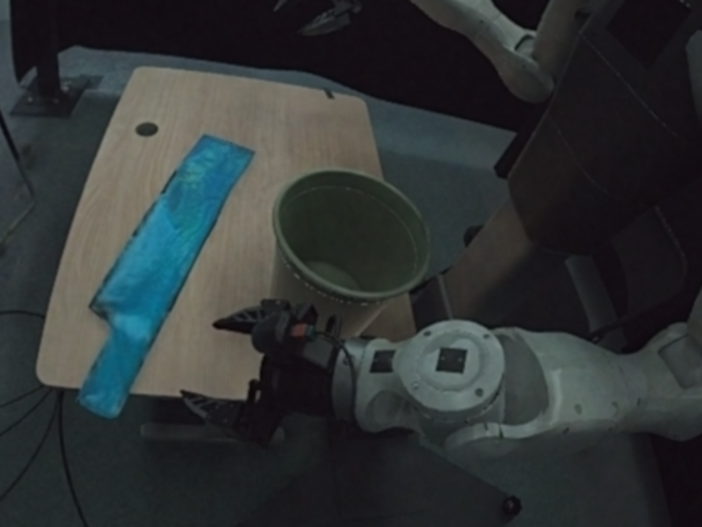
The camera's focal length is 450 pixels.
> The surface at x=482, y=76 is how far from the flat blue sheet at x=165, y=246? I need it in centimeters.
170.3cm.
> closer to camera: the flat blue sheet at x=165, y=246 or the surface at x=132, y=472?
The flat blue sheet at x=165, y=246.
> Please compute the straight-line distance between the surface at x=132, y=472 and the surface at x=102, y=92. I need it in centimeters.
160.4cm.
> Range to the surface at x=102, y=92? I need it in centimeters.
172.0cm.
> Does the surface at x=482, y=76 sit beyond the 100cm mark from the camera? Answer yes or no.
Yes.
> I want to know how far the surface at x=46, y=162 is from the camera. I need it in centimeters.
141.7cm.
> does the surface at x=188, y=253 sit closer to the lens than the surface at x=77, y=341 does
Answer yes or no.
No.
